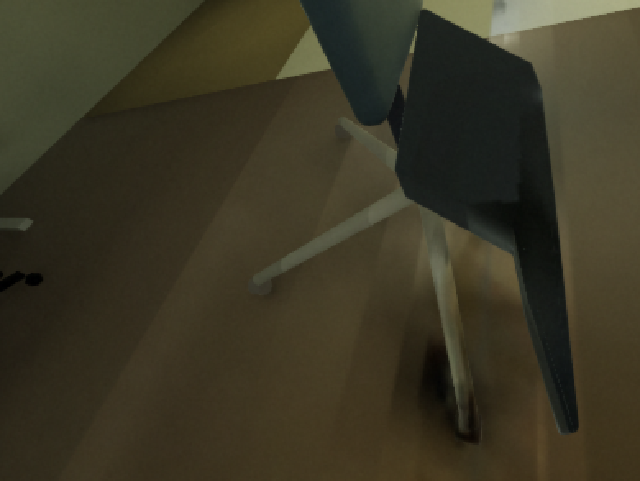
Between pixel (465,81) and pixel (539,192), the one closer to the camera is pixel (539,192).
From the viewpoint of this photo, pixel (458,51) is 19.3 inches away.
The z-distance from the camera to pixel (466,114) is 15.5 inches.
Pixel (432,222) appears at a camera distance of 29.7 inches.
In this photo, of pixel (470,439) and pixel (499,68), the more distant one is pixel (470,439).
